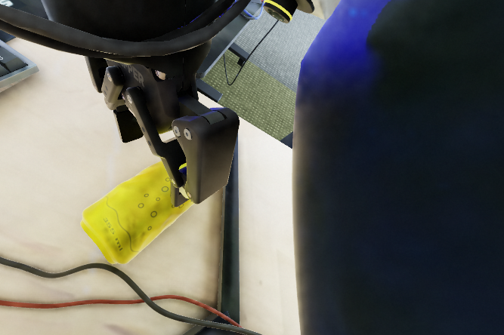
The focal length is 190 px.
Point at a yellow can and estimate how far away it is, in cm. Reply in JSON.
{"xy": [126, 213], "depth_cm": 17.5}
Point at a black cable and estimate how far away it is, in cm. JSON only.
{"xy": [169, 315], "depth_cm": 18.2}
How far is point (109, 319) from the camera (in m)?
0.19
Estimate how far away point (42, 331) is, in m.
0.17
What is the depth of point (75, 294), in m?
0.19
